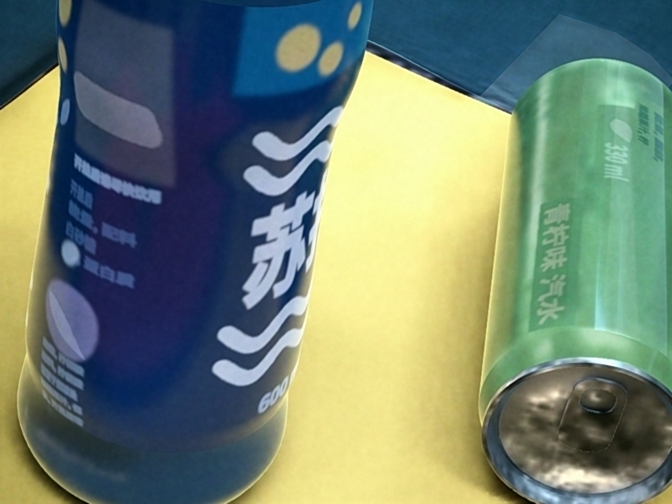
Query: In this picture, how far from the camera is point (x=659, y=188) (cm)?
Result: 52 cm
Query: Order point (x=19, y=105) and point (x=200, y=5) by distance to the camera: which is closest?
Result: Point (x=200, y=5)
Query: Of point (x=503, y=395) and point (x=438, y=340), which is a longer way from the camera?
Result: Point (x=438, y=340)
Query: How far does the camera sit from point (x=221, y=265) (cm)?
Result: 41 cm
